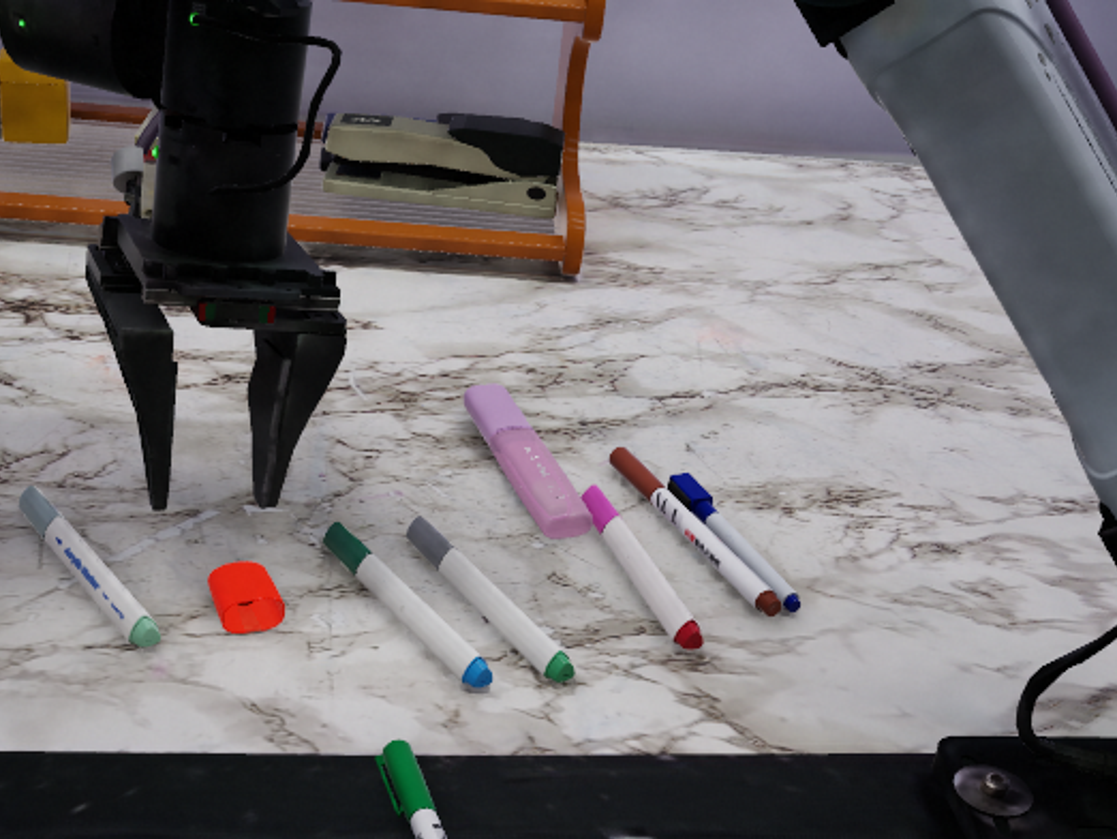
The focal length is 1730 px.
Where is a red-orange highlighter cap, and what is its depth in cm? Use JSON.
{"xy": [242, 606], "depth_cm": 73.8}
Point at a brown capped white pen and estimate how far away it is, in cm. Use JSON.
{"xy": [732, 566], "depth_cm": 79.0}
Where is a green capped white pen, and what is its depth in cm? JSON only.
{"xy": [409, 608], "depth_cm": 73.4}
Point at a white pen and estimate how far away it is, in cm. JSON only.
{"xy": [557, 660], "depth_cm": 71.2}
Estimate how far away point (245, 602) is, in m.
0.736
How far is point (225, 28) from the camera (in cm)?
67.2
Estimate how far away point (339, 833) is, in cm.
62.1
